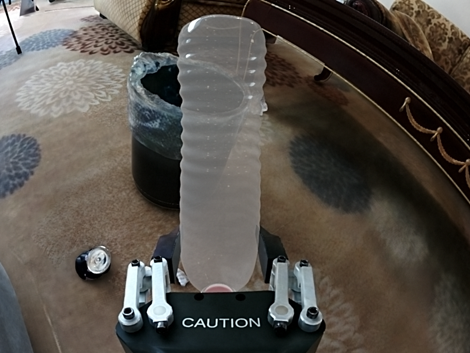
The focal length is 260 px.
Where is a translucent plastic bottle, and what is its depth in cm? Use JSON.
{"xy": [209, 79], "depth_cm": 12.8}
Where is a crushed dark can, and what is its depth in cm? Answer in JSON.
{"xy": [88, 268], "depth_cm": 44.2}
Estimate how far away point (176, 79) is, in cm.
55.2
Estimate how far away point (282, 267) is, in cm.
12.8
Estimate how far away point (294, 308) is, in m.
0.108
